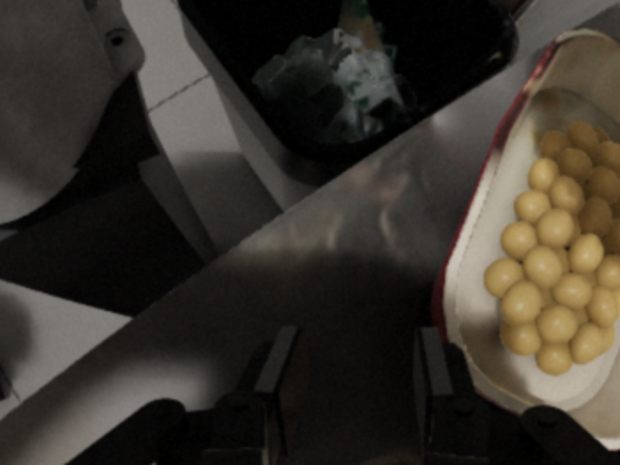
Depth to pixel [401, 297], please. I need it in m.
Answer: about 0.254 m
quick q: pixel [421, 46] farther from cam than pixel [385, 195]?
Answer: yes
What's the z-distance of the dough ball seen at [583, 262] from the camera, in m?
Answer: about 0.232 m
How far is it from pixel [90, 313] over to the dough ball seen at [583, 262], in m?
Answer: about 0.975 m
Find the depth of pixel [604, 317]. I need it in m.
Answer: about 0.225 m
how far is it pixel [421, 46] to pixel [45, 269]
I need it in m.
Answer: about 0.755 m
what is distance between pixel [385, 195] and pixel [264, 213]
I need it in m.
Answer: about 0.781 m
Compute the depth of pixel [45, 269] in camera coordinates. I need it in m.
Answer: about 0.321 m
